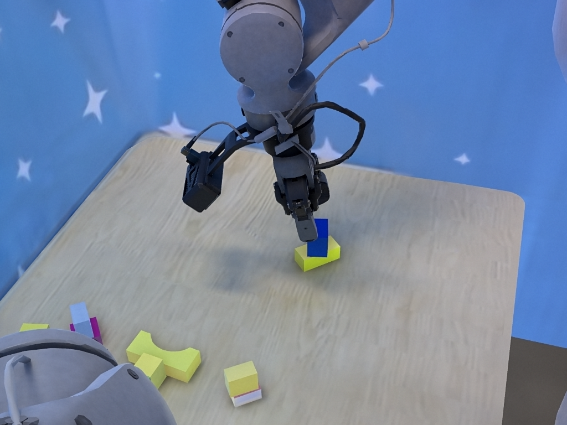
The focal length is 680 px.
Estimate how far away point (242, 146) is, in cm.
69.2
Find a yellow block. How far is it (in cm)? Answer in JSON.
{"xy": [236, 383], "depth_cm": 67.5}
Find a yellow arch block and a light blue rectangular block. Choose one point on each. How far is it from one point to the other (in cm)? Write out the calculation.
Yellow arch block: pixel (182, 367), depth ≈ 71.2 cm
Light blue rectangular block: pixel (81, 324), depth ≈ 73.2 cm
Offset across the image ≈ 12.0 cm
Depth offset = 73.2 - 71.2 = 2.0 cm
Distance = sqrt(offset across the image^2 + depth offset^2) = sqrt(12.0^2 + 2.0^2) = 12.2 cm
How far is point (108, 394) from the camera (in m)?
0.222
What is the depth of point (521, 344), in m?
1.683
